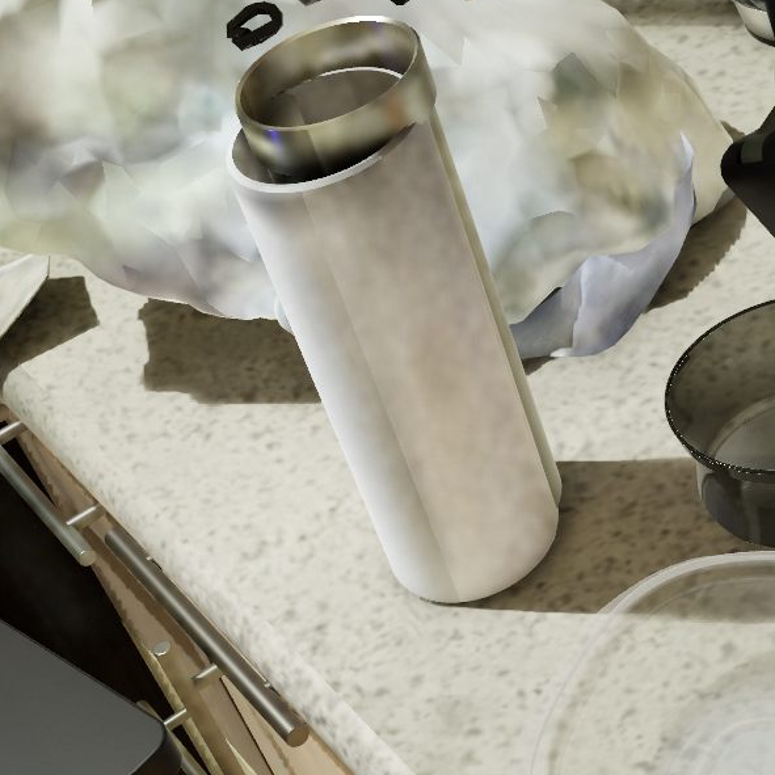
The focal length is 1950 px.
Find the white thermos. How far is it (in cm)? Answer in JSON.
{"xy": [349, 163], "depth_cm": 66.8}
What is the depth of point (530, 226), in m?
0.862
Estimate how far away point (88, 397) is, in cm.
96.0
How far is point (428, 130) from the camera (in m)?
0.683
